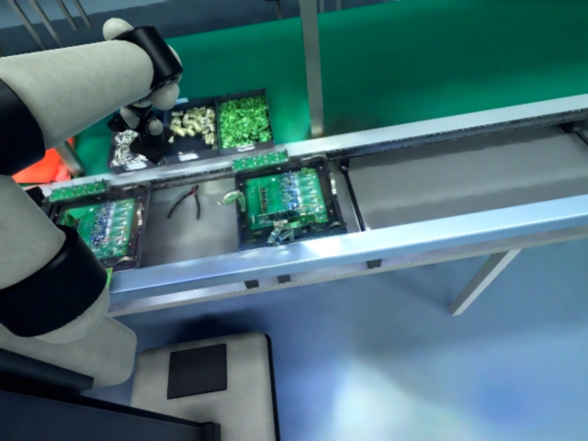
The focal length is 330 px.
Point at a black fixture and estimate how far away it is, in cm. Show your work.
Location: (266, 237)
Edges: (236, 209), (336, 192)
Apparent span = sqrt((336 - 236)^2 + (209 - 192)^2) = 101 px
True span ≈ 27.0 cm
Depth = focal length * true span / apparent span = 330 * 27.0 / 101 = 88.2 cm
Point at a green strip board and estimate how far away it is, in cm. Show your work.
Location: (281, 156)
Edges: (231, 164), (288, 154)
Apparent span = sqrt((288 - 231)^2 + (164 - 154)^2) = 58 px
True span ≈ 16.5 cm
Depth = focal length * true span / apparent span = 330 * 16.5 / 58 = 93.9 cm
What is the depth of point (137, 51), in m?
0.383
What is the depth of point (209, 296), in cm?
88.0
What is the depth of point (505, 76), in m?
1.070
